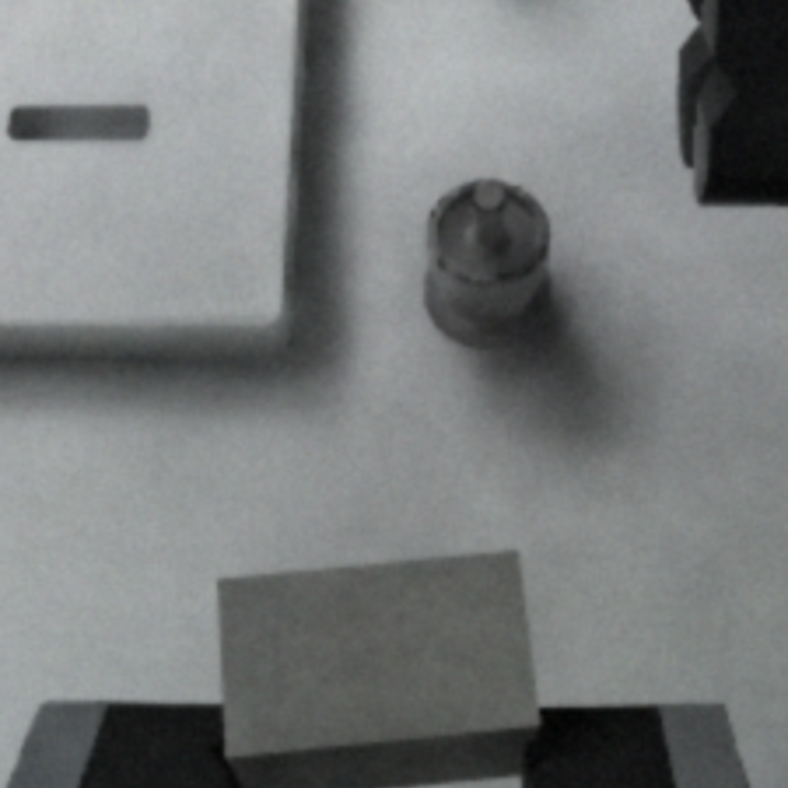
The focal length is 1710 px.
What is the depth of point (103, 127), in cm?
20.7
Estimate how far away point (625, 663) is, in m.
0.178
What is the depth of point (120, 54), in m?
0.207
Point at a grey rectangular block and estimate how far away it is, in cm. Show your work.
Location: (344, 688)
Edges: (221, 692), (531, 661)
Apparent span = sqrt((531 - 221)**2 + (692 - 661)**2) = 312 px
Real span ~ 2.1 cm
Distance from the camera = focal length * real span / apparent span = 1710 * 2.1 / 312 = 11.5 cm
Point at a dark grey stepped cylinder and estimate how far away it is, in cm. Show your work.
Location: (464, 292)
Edges: (427, 264), (549, 264)
Apparent span = 549 - 427 = 122 px
Real span ~ 1.3 cm
Distance from the camera = focal length * real span / apparent span = 1710 * 1.3 / 122 = 18.2 cm
